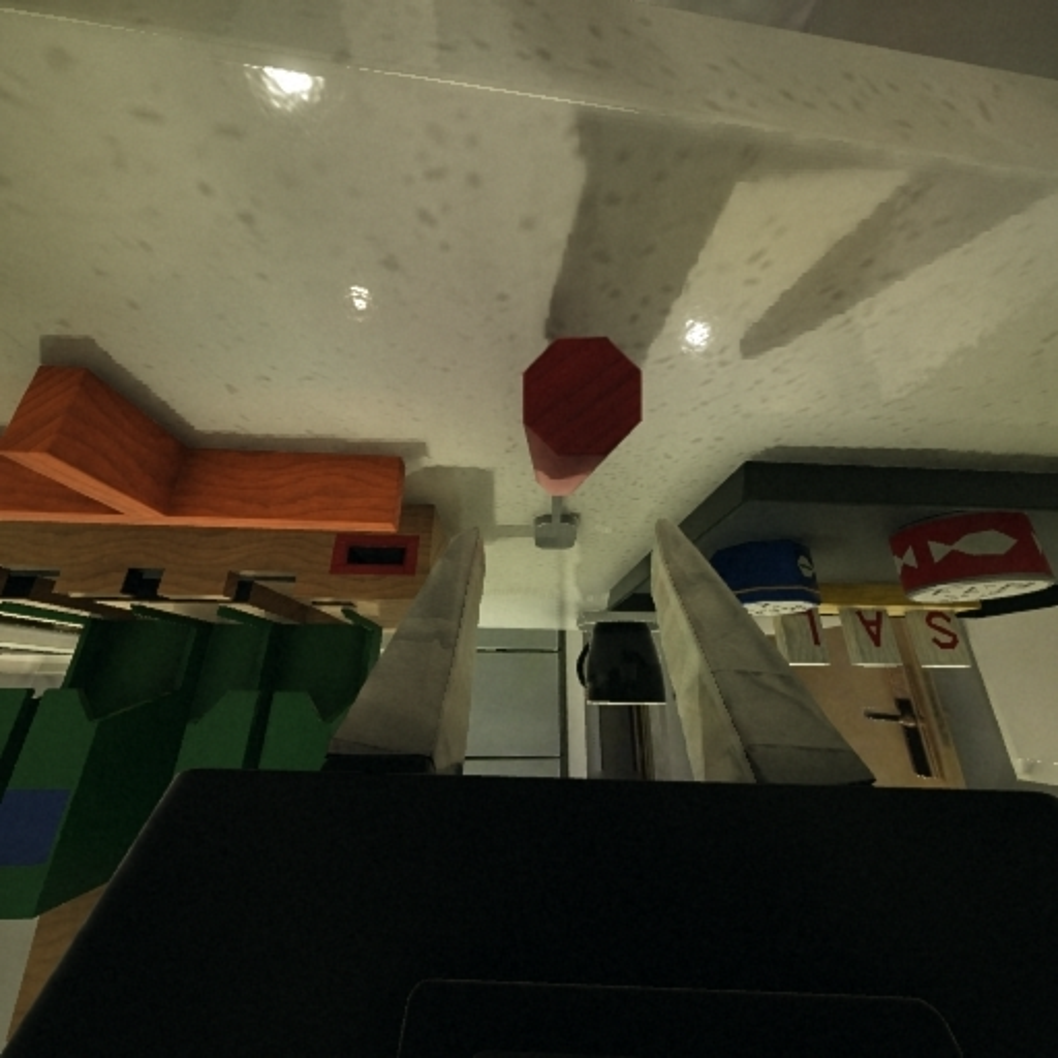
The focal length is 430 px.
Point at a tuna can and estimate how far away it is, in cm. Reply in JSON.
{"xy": [999, 546], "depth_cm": 19.8}
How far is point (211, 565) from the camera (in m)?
0.199
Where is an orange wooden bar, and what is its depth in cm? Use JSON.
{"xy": [73, 476], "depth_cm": 13.0}
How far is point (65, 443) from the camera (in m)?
0.123
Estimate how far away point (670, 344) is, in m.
0.119
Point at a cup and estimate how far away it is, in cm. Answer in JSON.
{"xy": [612, 645], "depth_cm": 47.9}
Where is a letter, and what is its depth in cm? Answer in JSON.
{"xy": [866, 647], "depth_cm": 34.1}
